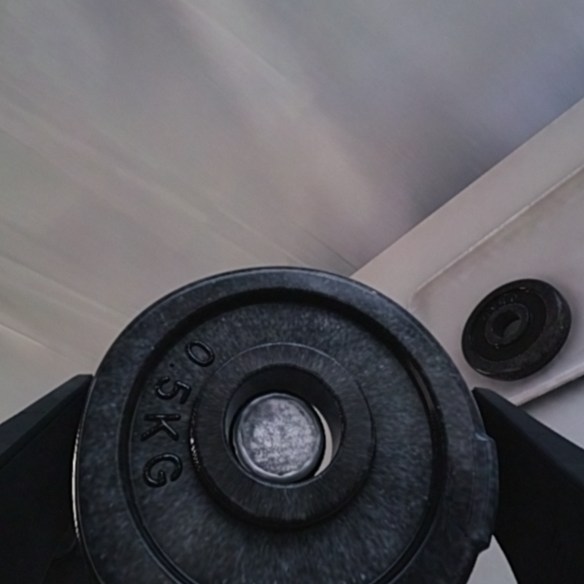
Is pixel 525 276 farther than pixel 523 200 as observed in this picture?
No

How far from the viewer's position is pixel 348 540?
3.78 inches

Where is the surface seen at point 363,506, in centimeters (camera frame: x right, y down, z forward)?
(1.5, 4.5, 10.0)

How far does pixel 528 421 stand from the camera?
0.11 m

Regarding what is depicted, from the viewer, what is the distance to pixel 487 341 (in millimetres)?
411

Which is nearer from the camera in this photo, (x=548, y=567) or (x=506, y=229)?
(x=548, y=567)

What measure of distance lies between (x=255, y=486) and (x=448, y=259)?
49.6 cm

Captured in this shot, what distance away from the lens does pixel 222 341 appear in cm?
11.9

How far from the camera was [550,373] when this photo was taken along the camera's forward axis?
361 millimetres

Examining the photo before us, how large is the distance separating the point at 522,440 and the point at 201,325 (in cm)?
7.8

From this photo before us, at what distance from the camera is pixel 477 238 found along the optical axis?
20.70 inches

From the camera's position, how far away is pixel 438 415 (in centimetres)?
10.8

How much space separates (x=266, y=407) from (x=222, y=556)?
34 mm

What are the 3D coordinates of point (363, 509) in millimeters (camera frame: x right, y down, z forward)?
(15, 45, 99)

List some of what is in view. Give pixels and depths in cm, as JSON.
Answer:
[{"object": "black plate", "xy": [246, 564], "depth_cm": 9.2}]

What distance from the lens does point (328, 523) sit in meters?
0.10

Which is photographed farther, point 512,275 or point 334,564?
point 512,275

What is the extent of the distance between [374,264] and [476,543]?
1.996 ft
